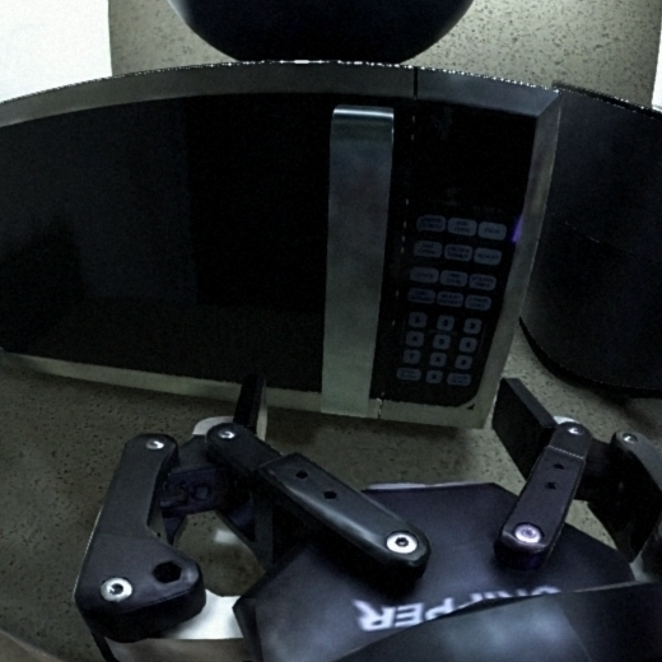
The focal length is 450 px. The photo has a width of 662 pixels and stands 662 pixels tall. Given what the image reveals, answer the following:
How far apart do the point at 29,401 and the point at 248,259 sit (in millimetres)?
286

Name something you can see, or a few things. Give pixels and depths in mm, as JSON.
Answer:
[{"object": "black microwave", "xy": [173, 284], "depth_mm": 303}]

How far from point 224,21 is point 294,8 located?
2.21 inches

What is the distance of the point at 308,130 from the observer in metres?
0.24

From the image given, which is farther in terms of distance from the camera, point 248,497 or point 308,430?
point 308,430

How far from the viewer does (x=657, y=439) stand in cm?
37.3

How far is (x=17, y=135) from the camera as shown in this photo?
24.9 centimetres

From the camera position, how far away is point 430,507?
9.3cm

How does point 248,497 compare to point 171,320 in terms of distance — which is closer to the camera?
point 248,497

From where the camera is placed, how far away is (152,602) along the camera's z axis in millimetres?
61

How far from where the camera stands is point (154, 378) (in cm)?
35.4

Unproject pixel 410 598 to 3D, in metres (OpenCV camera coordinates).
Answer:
(0.015, 0.046, 0.068)

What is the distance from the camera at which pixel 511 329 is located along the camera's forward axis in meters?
0.30

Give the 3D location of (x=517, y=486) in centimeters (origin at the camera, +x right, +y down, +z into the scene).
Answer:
(15.2, 12.2, 32.8)

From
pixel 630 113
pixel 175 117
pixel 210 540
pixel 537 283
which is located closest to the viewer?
pixel 175 117

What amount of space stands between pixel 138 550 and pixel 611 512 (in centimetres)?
13.2

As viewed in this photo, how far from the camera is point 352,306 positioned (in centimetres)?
25.4

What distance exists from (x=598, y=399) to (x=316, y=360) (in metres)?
0.32
